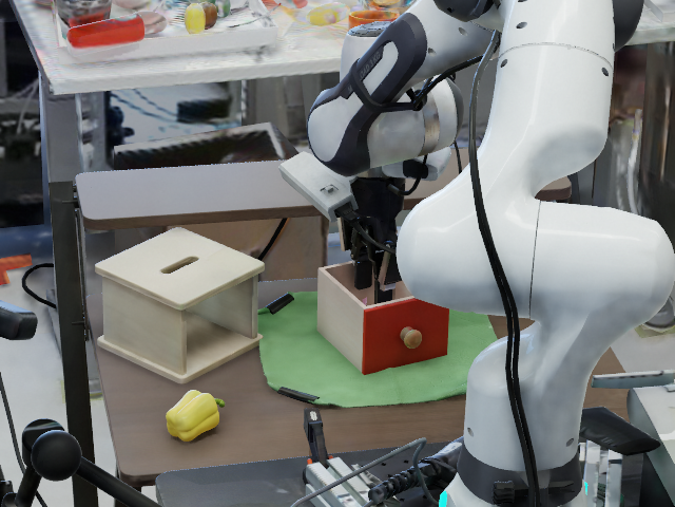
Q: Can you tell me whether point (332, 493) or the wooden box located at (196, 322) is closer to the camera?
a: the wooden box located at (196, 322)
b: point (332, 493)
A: b
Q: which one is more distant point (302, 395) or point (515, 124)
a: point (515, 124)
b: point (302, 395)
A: b
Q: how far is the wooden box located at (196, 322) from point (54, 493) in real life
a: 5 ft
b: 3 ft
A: b
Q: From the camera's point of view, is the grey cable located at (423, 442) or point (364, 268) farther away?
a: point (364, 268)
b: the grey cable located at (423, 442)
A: a
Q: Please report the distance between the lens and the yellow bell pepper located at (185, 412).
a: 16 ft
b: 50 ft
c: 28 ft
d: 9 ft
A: d
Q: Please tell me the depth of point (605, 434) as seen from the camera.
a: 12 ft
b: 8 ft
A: b
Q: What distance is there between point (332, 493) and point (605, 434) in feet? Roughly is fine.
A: 1 ft
